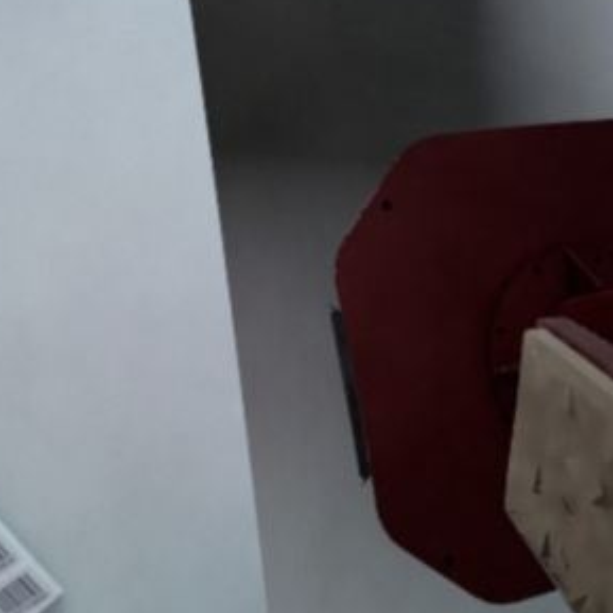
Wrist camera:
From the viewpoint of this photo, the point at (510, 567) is 0.777 metres away.
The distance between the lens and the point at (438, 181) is 0.807 metres.
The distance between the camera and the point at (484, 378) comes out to 0.792 metres.
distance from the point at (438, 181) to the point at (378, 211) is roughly 0.082 metres
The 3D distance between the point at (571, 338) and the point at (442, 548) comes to 0.763 metres.
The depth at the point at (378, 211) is 0.794 metres.
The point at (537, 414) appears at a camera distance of 0.069 metres.
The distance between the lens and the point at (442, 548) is 0.768 metres.
